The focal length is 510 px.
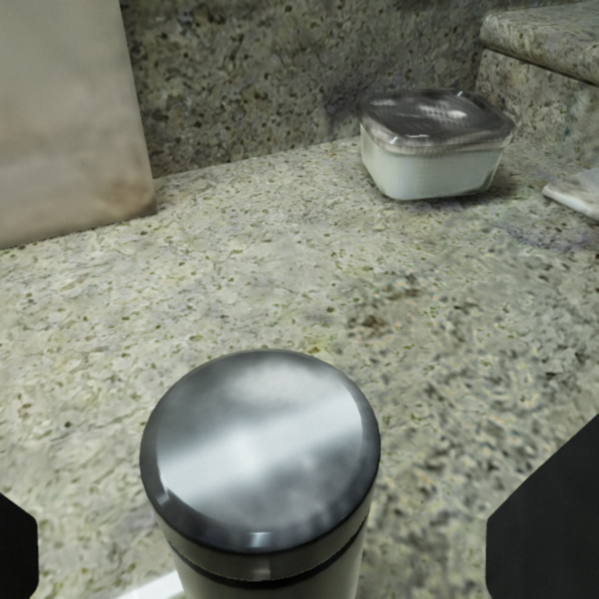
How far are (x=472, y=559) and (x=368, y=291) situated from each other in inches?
7.93

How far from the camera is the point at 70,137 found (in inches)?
16.60

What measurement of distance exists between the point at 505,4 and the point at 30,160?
0.554 meters

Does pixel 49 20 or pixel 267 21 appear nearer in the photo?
pixel 49 20

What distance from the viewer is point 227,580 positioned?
0.133 meters

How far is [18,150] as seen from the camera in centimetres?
41.0

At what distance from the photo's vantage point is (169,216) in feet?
1.574

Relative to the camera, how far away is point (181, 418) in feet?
0.472

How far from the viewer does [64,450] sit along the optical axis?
28.7 centimetres

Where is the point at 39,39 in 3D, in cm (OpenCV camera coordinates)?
(-19.4, -19.4, 38.4)

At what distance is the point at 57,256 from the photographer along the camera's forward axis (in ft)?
1.412

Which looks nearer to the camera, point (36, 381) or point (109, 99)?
point (36, 381)

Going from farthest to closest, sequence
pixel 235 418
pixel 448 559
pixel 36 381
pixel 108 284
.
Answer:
pixel 108 284
pixel 36 381
pixel 448 559
pixel 235 418

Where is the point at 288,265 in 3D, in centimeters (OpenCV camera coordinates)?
(-0.9, -2.8, 42.0)

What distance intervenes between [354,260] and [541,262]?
0.154 meters

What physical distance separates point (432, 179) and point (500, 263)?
10.8 centimetres

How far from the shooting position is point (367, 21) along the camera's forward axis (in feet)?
1.784

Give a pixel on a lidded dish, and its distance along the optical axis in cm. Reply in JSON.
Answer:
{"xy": [437, 136], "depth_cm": 44.9}
